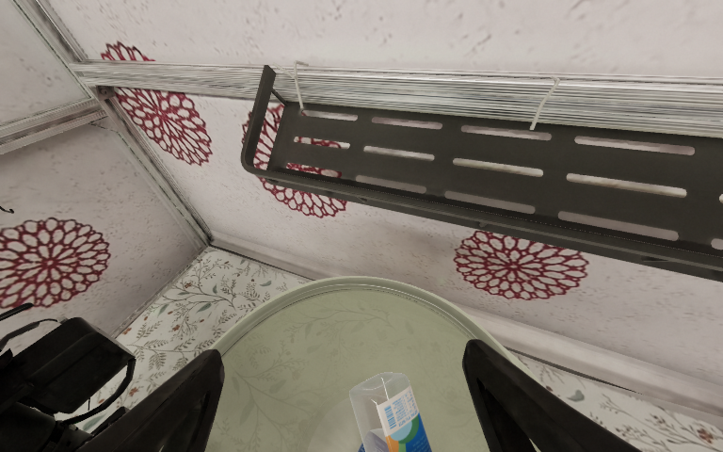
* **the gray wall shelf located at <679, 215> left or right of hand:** Right.
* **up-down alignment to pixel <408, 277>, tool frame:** Down: 22.3 cm.
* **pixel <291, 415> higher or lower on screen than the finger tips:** Lower.
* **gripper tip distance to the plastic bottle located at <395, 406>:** 22.5 cm.
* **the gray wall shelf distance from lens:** 17.8 cm.
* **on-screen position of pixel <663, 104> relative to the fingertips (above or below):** Above.
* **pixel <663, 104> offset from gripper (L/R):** Right: 22.0 cm.
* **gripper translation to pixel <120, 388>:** Left: 24.5 cm, down: 18.3 cm, forward: 11.6 cm.
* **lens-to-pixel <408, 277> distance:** 50.4 cm.
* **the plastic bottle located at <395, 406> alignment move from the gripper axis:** Right: 4.7 cm, down: 20.1 cm.
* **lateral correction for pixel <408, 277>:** Right.
